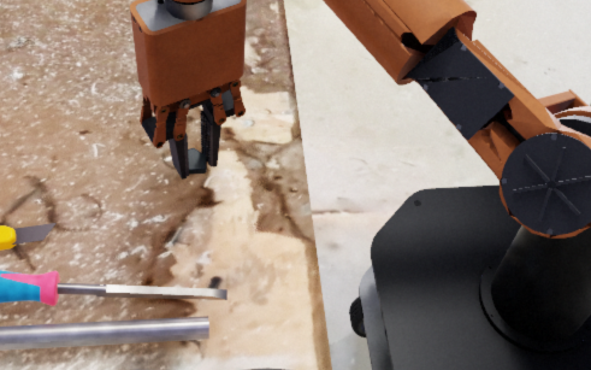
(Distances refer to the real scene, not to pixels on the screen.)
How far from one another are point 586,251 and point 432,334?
311mm

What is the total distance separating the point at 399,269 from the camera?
1356 millimetres

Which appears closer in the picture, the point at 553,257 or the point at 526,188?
the point at 526,188

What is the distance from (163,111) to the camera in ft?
2.198

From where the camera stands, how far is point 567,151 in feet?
1.401

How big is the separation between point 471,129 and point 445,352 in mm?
885

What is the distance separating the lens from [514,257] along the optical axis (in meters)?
1.223

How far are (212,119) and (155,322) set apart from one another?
184mm

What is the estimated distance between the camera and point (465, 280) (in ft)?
4.441

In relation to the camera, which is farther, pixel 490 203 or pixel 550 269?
pixel 490 203

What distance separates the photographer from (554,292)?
117.2 centimetres

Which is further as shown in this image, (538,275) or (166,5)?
(538,275)

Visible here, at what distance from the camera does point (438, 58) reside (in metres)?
0.454

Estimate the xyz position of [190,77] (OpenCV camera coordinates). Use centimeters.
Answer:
(-8.3, -8.5, 64.7)

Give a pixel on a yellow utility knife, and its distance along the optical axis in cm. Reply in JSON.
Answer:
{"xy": [12, 238], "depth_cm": 70.4}

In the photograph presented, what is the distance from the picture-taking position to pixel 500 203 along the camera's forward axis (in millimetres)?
1451

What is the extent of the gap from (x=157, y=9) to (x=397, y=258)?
0.849m

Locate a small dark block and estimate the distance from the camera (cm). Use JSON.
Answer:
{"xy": [196, 165], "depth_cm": 76.9}

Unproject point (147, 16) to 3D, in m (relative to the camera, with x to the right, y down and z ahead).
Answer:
(-0.110, -0.125, 0.601)
